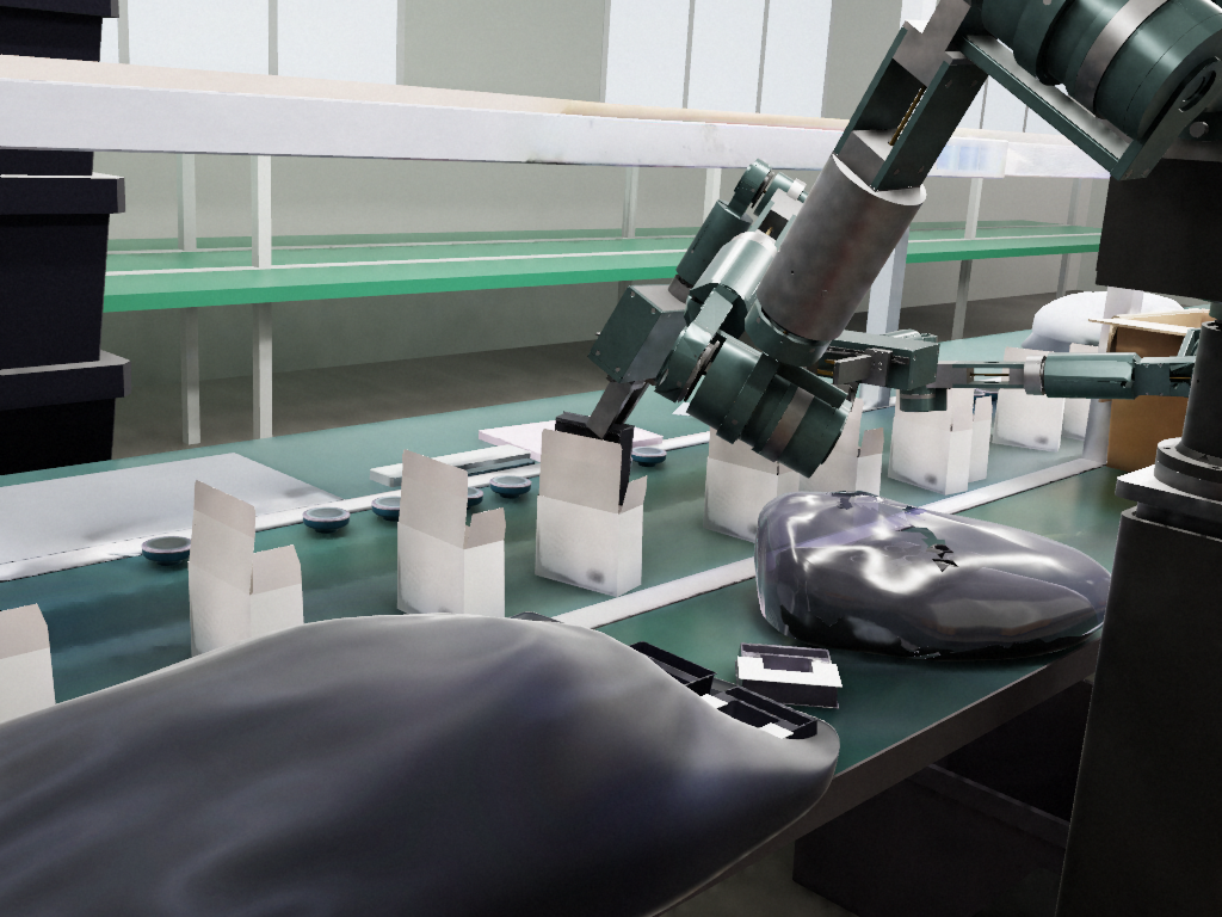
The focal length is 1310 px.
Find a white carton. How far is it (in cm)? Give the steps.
Location: (585, 488)
Edges: (586, 588), (595, 438)
Size in the image = √((595 - 586)² + (588 - 438)²) = 150 px
Real size ≈ 16.2 cm
Depth = focal length × real size / size in the image = 1310 × 16.2 / 150 = 141.5 cm
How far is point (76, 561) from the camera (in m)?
1.355
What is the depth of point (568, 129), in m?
1.184
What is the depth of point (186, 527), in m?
1.481
